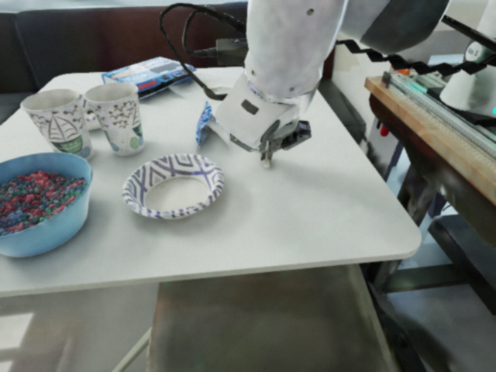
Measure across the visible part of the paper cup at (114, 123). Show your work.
Real size ≈ 13.2 cm
Edges: (110, 83), (117, 154)
Apparent size = √((117 − 110)² + (154 − 83)²) = 71 px
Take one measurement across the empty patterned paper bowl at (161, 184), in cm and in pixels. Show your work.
Real size ≈ 14.8 cm
Edges: (123, 199), (223, 174)
Apparent size = √((223 − 123)² + (199 − 174)²) = 103 px
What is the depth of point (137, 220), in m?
0.43
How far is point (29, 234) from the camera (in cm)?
33.6
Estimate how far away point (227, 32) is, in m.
1.39
